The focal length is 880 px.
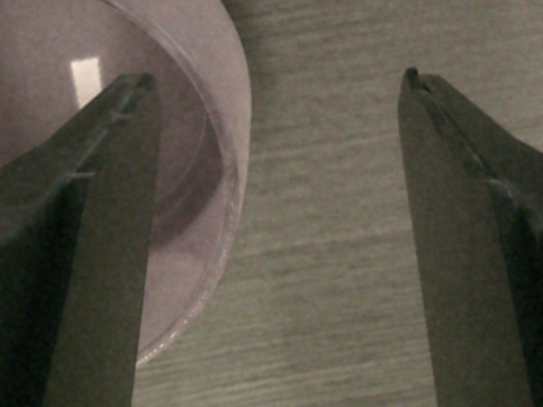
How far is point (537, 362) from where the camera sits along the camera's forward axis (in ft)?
0.272

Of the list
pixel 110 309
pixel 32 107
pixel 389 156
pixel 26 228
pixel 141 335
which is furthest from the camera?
pixel 389 156

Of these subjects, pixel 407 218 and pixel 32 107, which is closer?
pixel 32 107

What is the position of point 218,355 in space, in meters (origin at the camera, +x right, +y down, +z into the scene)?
(-0.017, 0.049, 0.284)

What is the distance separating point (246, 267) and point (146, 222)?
0.133 metres

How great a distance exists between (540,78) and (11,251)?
21.2cm

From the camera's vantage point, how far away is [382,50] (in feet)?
0.834

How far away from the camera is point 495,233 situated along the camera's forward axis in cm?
9.1

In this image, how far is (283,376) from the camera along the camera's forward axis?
0.288 meters

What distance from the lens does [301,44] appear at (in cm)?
25.2

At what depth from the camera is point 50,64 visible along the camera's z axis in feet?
0.783

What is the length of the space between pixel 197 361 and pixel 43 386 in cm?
20.1

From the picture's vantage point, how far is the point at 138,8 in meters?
0.160

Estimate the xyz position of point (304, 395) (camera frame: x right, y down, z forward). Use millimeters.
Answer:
(11, 63, 291)

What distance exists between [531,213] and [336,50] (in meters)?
0.171

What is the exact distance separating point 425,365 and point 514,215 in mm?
209

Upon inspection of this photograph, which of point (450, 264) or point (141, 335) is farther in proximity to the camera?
point (141, 335)

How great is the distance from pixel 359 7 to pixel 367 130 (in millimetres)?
37

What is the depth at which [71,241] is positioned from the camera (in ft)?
0.311

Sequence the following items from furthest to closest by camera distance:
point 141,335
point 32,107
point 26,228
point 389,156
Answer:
point 389,156 > point 32,107 > point 141,335 > point 26,228

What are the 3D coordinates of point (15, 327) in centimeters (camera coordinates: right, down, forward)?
(-2.4, 1.2, 8.3)

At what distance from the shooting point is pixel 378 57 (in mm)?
255

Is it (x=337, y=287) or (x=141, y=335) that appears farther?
(x=337, y=287)
